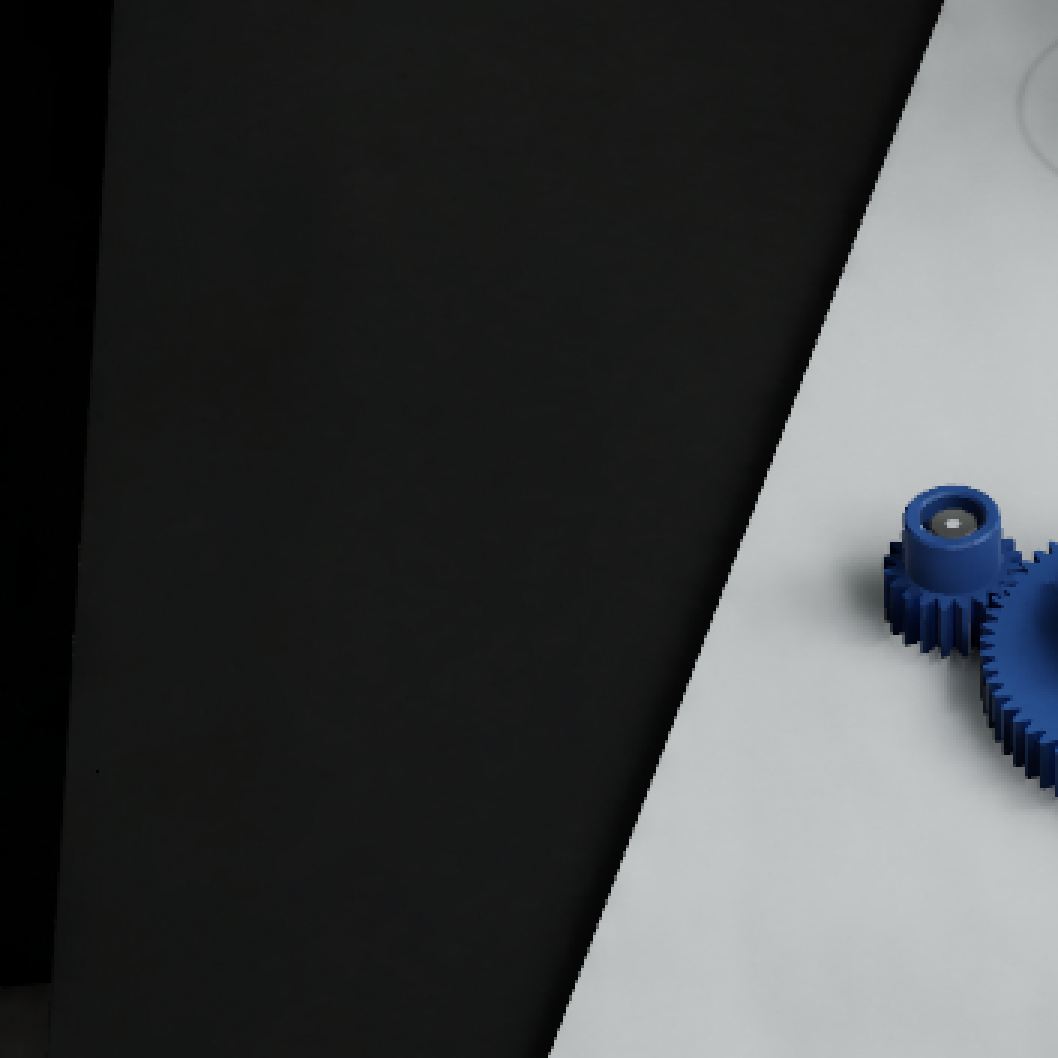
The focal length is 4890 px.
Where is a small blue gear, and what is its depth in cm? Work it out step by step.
Position in the image: (948, 585)
Edges: (920, 641), (984, 491)
Span in pixels = √((984 − 920)² + (641 − 491)²) = 163 px
Physical span ≈ 2.6 cm
Depth = focal length × physical span ÷ span in pixels = 4890 × 2.6 ÷ 163 = 78.0 cm
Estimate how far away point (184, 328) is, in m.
0.86
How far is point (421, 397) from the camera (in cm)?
84.4
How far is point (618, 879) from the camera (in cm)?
74.6
